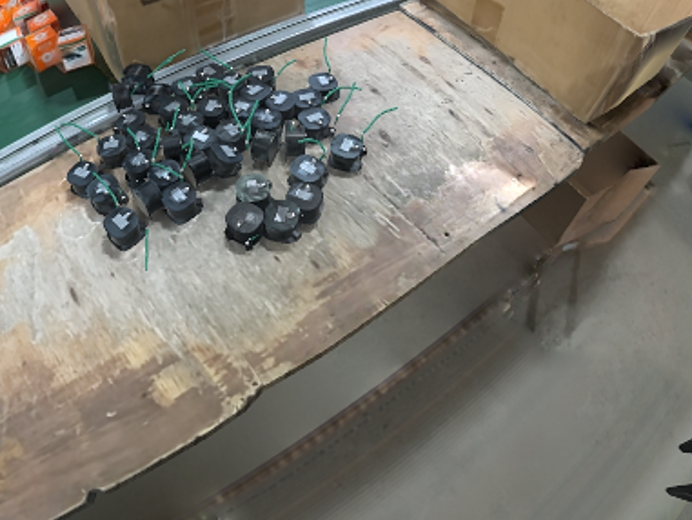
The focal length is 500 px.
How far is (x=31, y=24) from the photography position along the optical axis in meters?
0.59

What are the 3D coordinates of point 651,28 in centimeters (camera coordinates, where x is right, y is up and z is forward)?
(51.3, 37.0, 65.6)

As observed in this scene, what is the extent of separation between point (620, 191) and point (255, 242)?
106.7cm

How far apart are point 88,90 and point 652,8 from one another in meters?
0.88

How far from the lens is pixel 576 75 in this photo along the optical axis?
549 millimetres

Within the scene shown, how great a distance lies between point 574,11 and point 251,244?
0.45 metres

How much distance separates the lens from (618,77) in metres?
0.51

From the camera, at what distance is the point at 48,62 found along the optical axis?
0.60m

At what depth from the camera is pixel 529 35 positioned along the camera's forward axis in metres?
0.57

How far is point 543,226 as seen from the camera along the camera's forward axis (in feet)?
4.44

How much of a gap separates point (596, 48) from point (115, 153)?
1.834 ft

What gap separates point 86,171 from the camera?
0.46 meters

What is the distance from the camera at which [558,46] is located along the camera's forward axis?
1.791 feet

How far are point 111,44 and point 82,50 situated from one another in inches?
4.39

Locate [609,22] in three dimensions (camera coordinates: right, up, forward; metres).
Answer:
(0.302, 0.260, 0.464)

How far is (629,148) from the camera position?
124.7cm

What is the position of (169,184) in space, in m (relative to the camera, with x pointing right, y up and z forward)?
(-0.174, 0.073, 0.468)

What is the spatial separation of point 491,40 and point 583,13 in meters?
0.18
